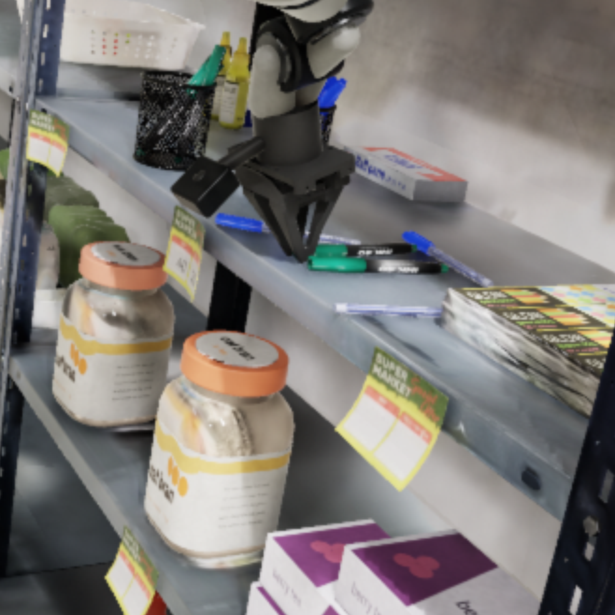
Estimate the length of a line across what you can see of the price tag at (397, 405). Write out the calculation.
Actual size ≈ 7.3 cm
Opposite edges: (364, 457), (418, 375)
Apparent size = √((418 - 364)² + (457 - 375)²) = 98 px
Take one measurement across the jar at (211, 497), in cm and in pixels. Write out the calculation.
Actual size ≈ 18.0 cm
Opposite edges: (201, 558), (230, 396)
Apparent size = √((230 - 201)² + (558 - 396)²) = 165 px
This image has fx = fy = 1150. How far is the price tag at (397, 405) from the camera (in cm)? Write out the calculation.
Distance from the camera = focal length × actual size / apparent size = 1150 × 7.3 / 98 = 85.7 cm
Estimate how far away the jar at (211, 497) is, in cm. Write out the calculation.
Distance from the camera = focal length × actual size / apparent size = 1150 × 18.0 / 165 = 125.5 cm
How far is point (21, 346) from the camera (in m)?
1.709
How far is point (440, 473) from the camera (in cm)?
151.4
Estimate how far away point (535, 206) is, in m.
1.352
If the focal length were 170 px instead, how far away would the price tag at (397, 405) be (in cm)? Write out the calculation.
Distance from the camera = focal length × actual size / apparent size = 170 × 7.3 / 98 = 12.7 cm
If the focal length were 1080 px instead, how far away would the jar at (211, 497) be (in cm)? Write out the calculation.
Distance from the camera = focal length × actual size / apparent size = 1080 × 18.0 / 165 = 117.8 cm
